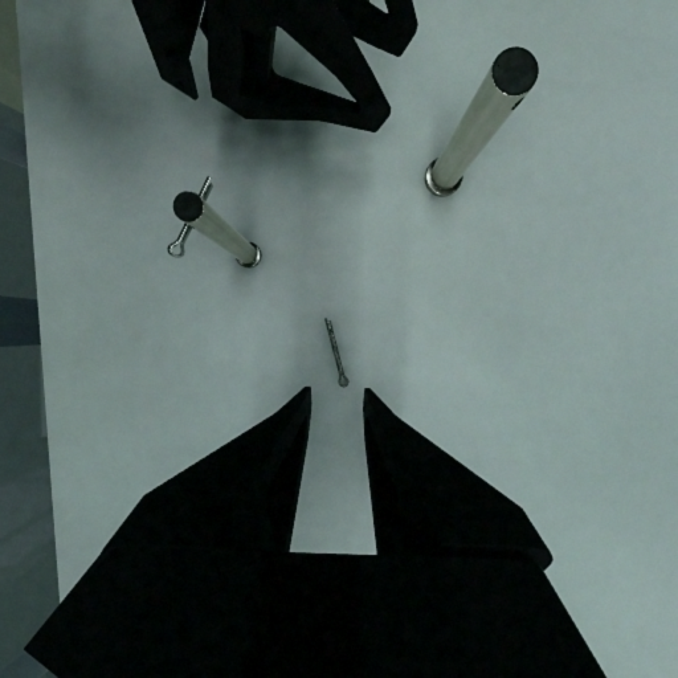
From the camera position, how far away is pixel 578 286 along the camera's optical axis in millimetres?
156

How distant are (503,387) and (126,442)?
0.287m

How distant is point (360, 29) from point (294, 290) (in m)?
0.145

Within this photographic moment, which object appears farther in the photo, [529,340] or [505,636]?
[529,340]

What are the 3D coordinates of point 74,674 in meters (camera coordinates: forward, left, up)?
(0.025, 0.031, -0.039)

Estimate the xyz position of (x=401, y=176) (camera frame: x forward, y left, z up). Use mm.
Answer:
(154, -45, 116)

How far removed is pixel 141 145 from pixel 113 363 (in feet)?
0.523

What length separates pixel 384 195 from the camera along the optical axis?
15.4 centimetres

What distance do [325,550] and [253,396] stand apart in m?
0.131

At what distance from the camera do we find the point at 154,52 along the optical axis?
0.090 metres

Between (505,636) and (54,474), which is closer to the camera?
(505,636)

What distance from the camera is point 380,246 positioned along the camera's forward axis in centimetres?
15.6

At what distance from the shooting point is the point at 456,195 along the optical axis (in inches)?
6.06

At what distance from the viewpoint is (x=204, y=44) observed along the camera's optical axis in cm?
15.1

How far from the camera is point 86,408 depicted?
163mm

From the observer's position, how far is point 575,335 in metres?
0.158

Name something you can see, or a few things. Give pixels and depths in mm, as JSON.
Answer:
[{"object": "wide silver metal pin", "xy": [470, 134], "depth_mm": 110}, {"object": "thin silver metal pin", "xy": [208, 219], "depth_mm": 98}]

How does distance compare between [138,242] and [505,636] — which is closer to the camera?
[505,636]
